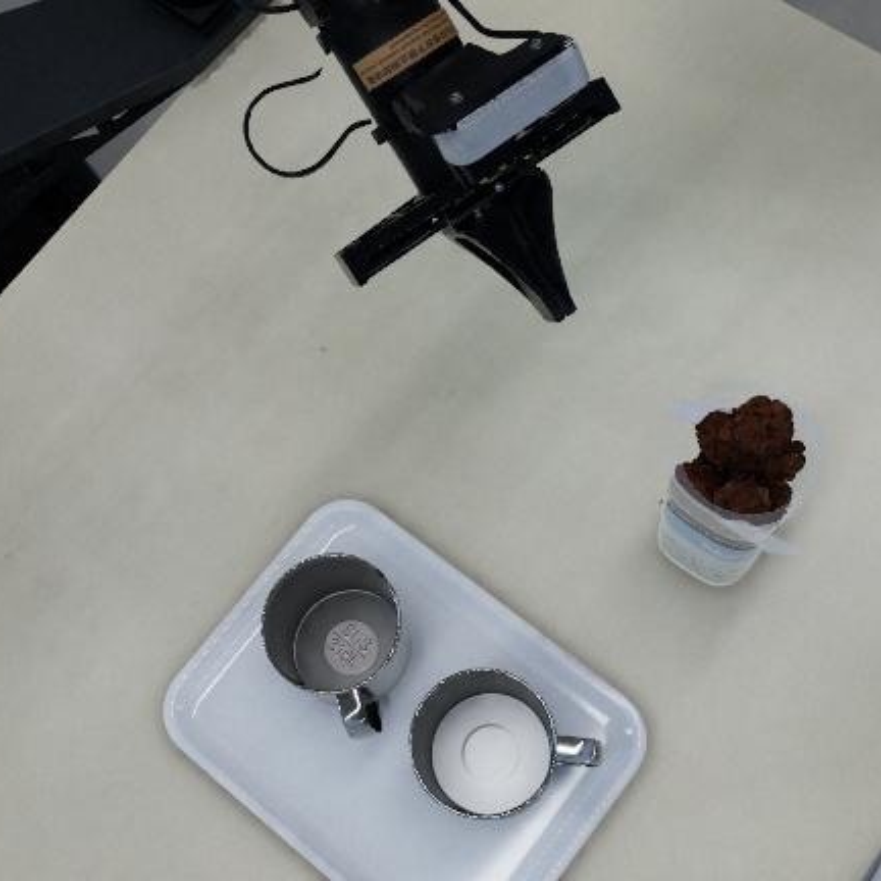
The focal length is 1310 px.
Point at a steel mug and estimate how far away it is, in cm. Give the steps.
Location: (339, 655)
Opposite edges: (300, 689), (391, 586)
Span in the image = √((391 − 300)² + (689 − 586)²) = 137 px
Actual span ≈ 7.9 cm
Distance = focal length × actual span / span in the image = 1310 × 7.9 / 137 = 75.5 cm
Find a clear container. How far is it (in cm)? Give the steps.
Location: (716, 545)
Opposite edges: (665, 476), (813, 490)
Span in the image = √((813 − 665)² + (490 − 476)²) = 149 px
Actual span ≈ 7.6 cm
Distance = focal length × actual span / span in the image = 1310 × 7.6 / 149 = 66.8 cm
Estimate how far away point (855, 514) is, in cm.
83.6
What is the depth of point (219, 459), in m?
0.892
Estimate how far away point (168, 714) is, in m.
0.824
